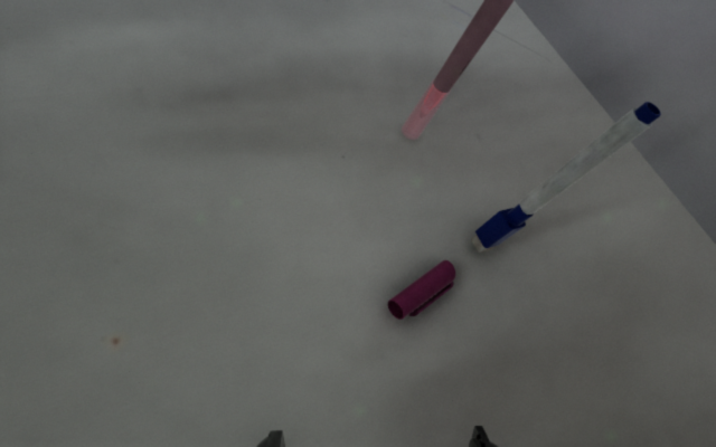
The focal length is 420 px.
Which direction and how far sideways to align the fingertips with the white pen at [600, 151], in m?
0.096 m right
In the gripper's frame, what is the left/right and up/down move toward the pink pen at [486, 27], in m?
0.059 m right, 0.071 m up
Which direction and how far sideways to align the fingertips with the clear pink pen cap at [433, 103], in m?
0.040 m right
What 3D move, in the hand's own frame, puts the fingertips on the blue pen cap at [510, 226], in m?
0.076 m right, 0.020 m down, 0.125 m forward
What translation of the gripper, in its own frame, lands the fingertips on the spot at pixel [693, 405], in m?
0.193 m right, 0.125 m down, 0.095 m forward
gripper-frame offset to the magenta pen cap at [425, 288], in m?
0.029 m right, 0.040 m down, 0.098 m forward
